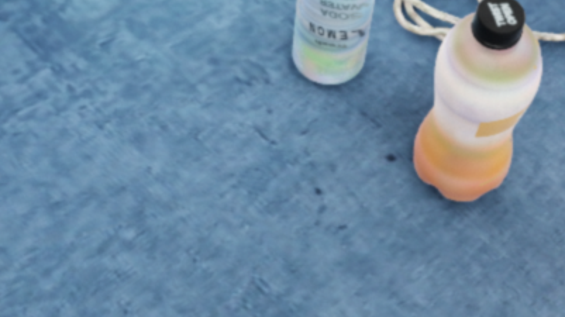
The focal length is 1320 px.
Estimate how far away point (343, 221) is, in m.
0.96
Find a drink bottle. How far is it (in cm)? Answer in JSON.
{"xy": [471, 134], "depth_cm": 89.4}
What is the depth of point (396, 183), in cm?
98.4
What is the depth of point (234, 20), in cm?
103.6
